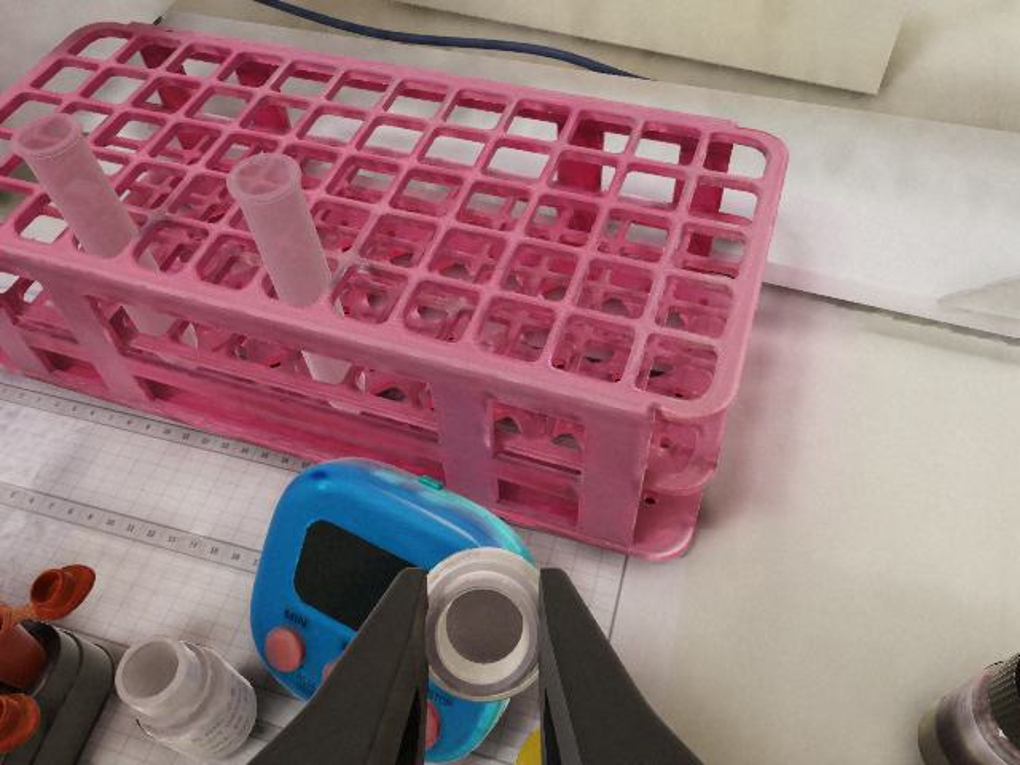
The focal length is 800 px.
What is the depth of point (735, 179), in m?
0.22
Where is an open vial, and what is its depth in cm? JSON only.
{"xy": [493, 582], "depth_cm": 10.6}
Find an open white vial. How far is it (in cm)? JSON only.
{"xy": [171, 690], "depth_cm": 17.1}
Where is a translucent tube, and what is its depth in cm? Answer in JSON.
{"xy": [72, 179], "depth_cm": 19.7}
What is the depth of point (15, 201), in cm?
33.3
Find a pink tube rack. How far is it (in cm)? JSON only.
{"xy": [396, 341], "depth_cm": 19.3}
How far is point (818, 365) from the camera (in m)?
0.27
